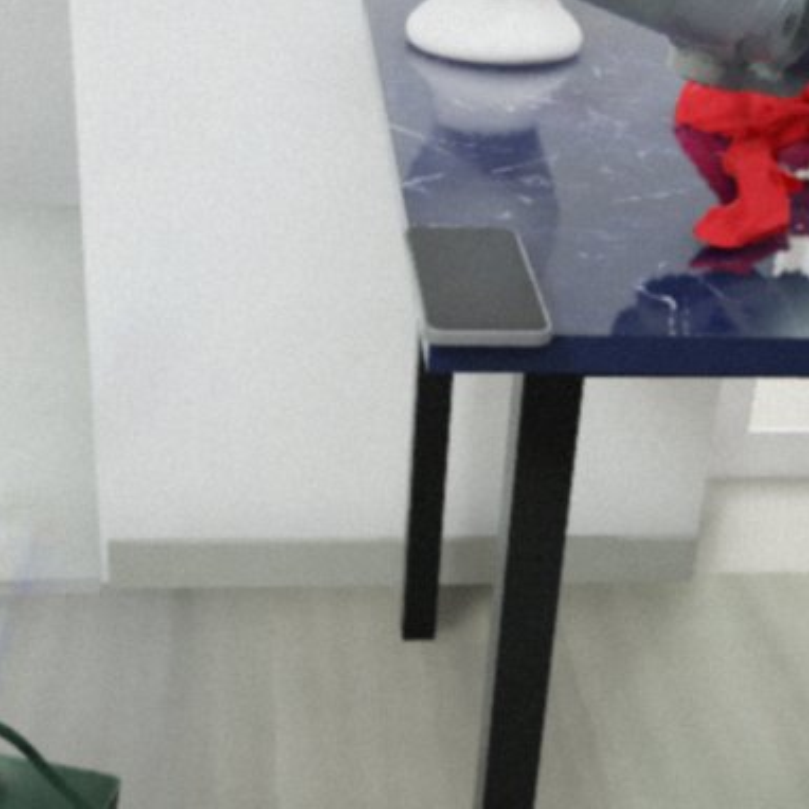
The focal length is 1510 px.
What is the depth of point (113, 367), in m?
1.772
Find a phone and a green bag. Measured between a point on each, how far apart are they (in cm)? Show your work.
Phone: at (479, 280), depth ≈ 92.2 cm
Green bag: at (24, 780), depth ≈ 134.5 cm
Gap in the image plane ≈ 57.8 cm
Depth gap = 134.5 - 92.2 = 42.3 cm
Total distance = √(gap in the image plane² + depth gap²) = √(57.8² + 42.3²) = 71.6 cm
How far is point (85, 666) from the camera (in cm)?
176.7
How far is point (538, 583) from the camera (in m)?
1.055
